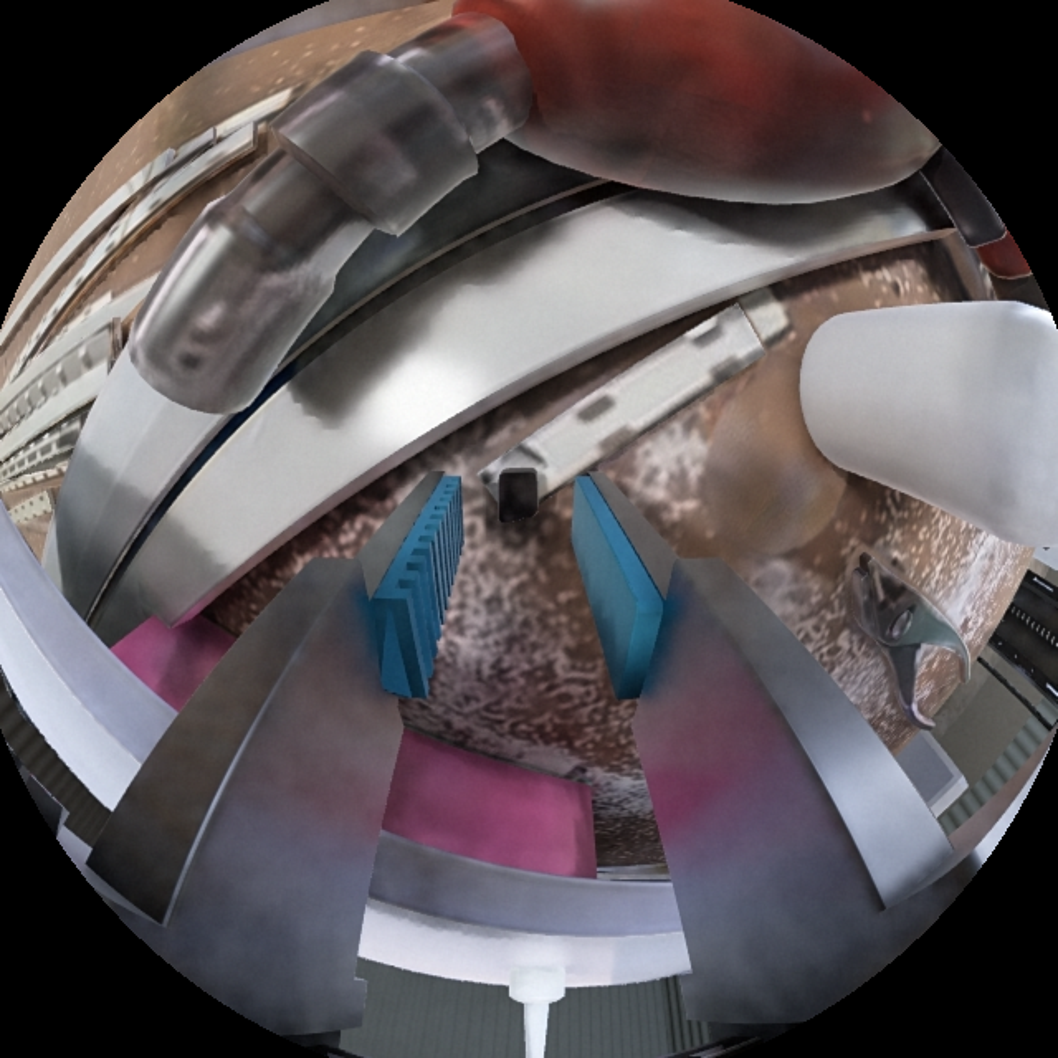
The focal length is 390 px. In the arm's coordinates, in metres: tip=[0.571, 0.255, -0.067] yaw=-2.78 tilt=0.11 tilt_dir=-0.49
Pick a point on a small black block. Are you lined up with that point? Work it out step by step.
Small black block: at (509, 481)
Spot straight below the gripper: (518, 498)
Offset right in the image ~ -0.002 m
Offset up in the image ~ 0.004 m
Image right, in the arm's axes = (cos(yaw), sin(yaw)) = (cos(-2.78), sin(-2.78)) = (-0.935, -0.354)
Image up, in the arm's axes = (-sin(yaw), cos(yaw)) = (0.354, -0.935)
Move = offset right * image right + offset up * image up = -0.002 * (-0.935, -0.354) + 0.004 * (0.354, -0.935) = (0.003, -0.003) m
Goal = tip + move = (0.571, 0.255) + (0.003, -0.003) = (0.574, 0.252) m
Distance to move = sqrt(0.003**2 + (-0.003)**2) = 0.004 m
Lined up (within 0.02 m)? 0.004 < 0.02, so yes
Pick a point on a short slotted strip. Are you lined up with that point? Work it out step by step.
Short slotted strip: at (698, 366)
Spot straight below the gripper: (518, 498)
Offset right in the image ~ 0.045 m
Offset up in the image ~ 0.035 m
Image right, in the arm's axes = (cos(yaw), sin(yaw)) = (cos(-2.78), sin(-2.78)) = (-0.935, -0.354)
Image up, in the arm's axes = (-sin(yaw), cos(yaw)) = (0.354, -0.935)
Move = offset right * image right + offset up * image up = 0.045 * (-0.935, -0.354) + 0.035 * (0.354, -0.935) = (-0.030, -0.049) m
Goal = tip + move = (0.571, 0.255) + (-0.030, -0.049) = (0.541, 0.206) m
Distance to move = sqrt((-0.030)**2 + (-0.049)**2) = 0.057 m
Lined up (within 0.02 m)? 0.057 >= 0.02, so no
